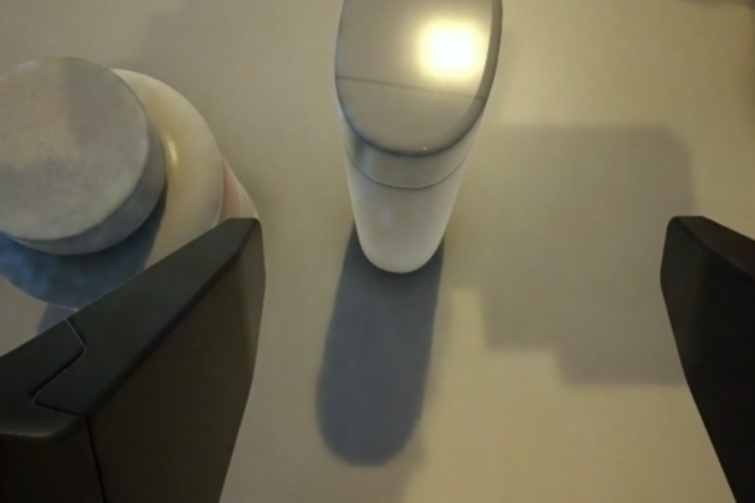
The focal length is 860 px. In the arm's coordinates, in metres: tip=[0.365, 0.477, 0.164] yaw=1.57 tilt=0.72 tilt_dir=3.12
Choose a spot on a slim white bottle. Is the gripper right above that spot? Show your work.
Slim white bottle: at (395, 222)
Going straight down, the gripper lands at: (421, 350)
Gap right in the image ~ -0.008 m
Gap up in the image ~ 0.022 m
Image right, in the arm's axes = (cos(yaw), sin(yaw)) = (cos(1.57), sin(1.57)) = (0.001, 1.000)
Image up, in the arm's axes = (-sin(yaw), cos(yaw)) = (-1.000, 0.001)
Move = gap right * image right + gap up * image up = -0.008 * (0.001, 1.000) + 0.022 * (-1.000, 0.001) = (-0.022, -0.008) m
Goal = tip + move = (0.365, 0.477) + (-0.022, -0.008) = (0.343, 0.469) m
Length of the move = sqrt((-0.022)**2 + (-0.008)**2) = 0.023 m
Lined up (within 0.02 m)? 0.023 >= 0.02, so no
